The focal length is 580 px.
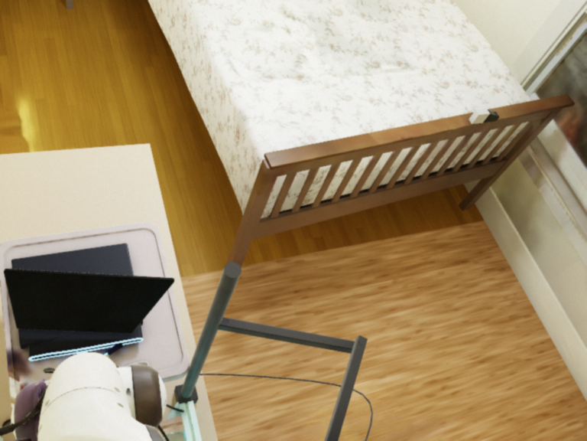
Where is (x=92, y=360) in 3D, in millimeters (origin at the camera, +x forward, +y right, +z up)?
(771, -268, -187)

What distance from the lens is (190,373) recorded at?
139.7cm

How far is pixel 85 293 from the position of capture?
124.0 centimetres

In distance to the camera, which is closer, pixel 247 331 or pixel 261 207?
pixel 247 331

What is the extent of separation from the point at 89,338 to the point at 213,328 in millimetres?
378

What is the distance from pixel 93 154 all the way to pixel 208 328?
3.343 feet

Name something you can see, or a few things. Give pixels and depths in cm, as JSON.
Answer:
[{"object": "laptop", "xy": [72, 311], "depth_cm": 128.0}]

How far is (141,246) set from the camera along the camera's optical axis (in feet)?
5.046

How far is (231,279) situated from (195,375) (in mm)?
519

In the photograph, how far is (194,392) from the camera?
5.152 feet

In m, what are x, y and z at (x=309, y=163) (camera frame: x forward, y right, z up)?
(2.152, 0.058, 0.212)

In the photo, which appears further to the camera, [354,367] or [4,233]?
[4,233]

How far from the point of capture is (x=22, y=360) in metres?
1.311

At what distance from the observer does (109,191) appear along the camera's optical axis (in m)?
1.878

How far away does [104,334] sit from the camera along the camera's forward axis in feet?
4.468

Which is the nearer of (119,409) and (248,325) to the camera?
(119,409)

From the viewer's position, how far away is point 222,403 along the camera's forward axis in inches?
96.29

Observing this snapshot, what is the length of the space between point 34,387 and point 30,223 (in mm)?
1043
